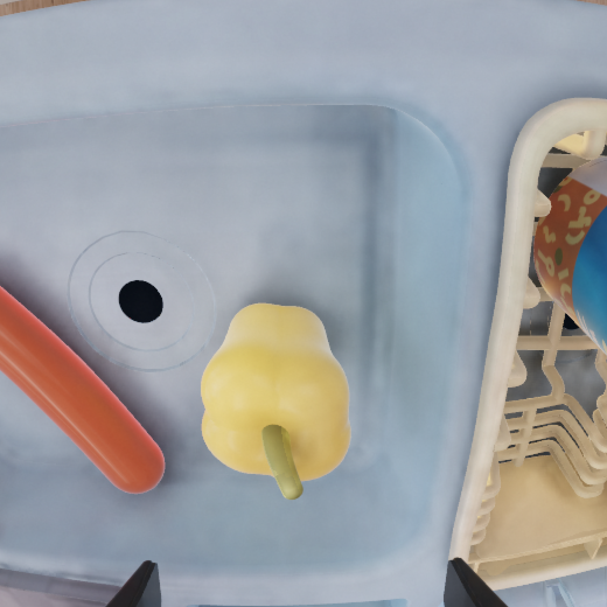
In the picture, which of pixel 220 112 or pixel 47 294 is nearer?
pixel 220 112

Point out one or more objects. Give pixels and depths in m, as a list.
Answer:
- yellow dish rack [555, 515]: 0.197 m
- yellow bell pepper [271, 416]: 0.155 m
- red orange toy sausage [102, 414]: 0.197 m

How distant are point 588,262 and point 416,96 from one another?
0.07 meters

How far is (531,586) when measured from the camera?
20.2 centimetres

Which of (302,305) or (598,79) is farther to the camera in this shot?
(302,305)

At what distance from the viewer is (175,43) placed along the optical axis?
11.1 cm

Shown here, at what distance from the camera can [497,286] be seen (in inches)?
5.55

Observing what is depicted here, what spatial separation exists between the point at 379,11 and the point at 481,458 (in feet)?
0.43

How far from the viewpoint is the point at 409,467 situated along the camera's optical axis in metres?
0.20

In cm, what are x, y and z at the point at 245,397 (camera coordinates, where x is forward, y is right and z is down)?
(15.1, -1.6, 2.6)

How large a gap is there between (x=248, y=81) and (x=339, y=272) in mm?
94

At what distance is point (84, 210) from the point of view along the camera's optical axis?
0.18 m

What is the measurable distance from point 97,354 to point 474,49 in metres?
0.18

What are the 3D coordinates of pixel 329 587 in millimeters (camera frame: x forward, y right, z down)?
(198, 11, 114)

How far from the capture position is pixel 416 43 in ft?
0.37

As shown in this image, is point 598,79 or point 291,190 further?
point 291,190

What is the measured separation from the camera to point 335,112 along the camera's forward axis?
0.564ft

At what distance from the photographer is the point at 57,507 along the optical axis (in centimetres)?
21.7
